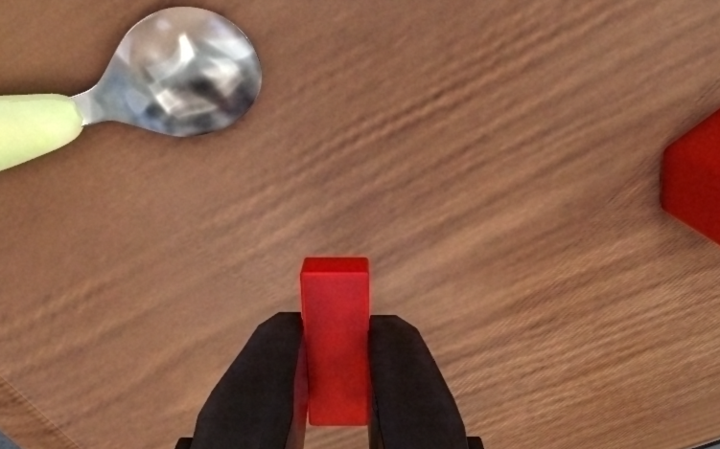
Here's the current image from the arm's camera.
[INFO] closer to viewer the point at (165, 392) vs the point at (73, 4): point at (73, 4)
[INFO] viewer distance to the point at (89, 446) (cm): 20
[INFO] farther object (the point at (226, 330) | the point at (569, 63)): point at (226, 330)
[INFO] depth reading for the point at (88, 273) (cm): 16
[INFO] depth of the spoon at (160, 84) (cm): 12
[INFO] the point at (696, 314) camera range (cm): 17
